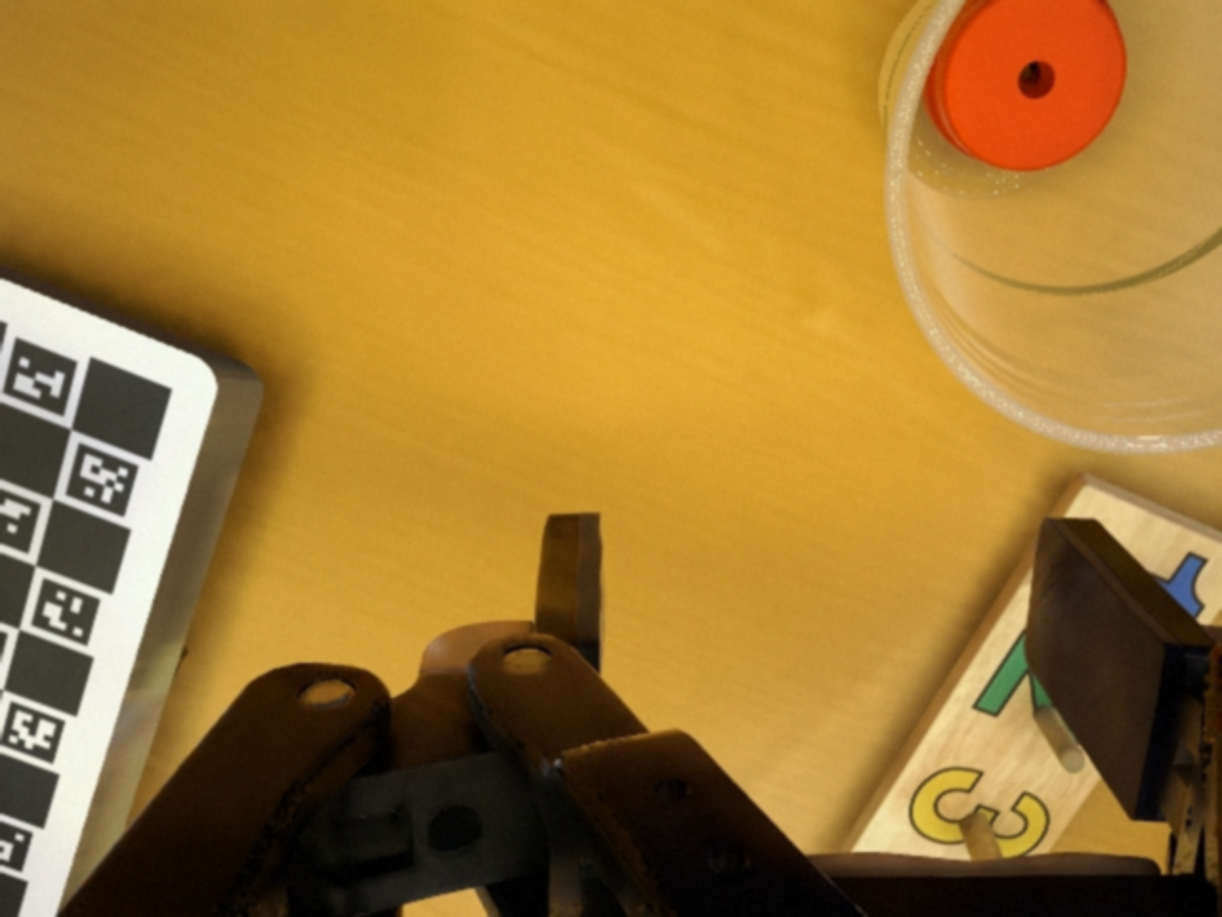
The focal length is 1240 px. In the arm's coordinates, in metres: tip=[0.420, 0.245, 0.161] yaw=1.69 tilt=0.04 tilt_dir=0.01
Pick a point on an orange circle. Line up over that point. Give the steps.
Orange circle: at (1009, 37)
Going straight down, the gripper lands at: (717, 285)
Offset right in the picture ≈ 0.055 m
Offset up in the picture ≈ 0.061 m
Picture right, in the arm's axes = (cos(yaw), sin(yaw)) = (cos(1.69), sin(1.69)) = (-0.119, 0.993)
Picture up, in the arm's axes = (-sin(yaw), cos(yaw)) = (-0.993, -0.119)
Move = offset right × picture right + offset up × picture up = 0.055 × (-0.119, 0.993) + 0.061 × (-0.993, -0.119) = (-0.067, 0.047) m
Target = tip + move = (0.420, 0.245) + (-0.067, 0.047) = (0.353, 0.292) m
Distance to move = √((-0.067)² + 0.047²) = 0.082 m
Lined up before moving (within 0.02 m)? 0.082 ≥ 0.02, so no
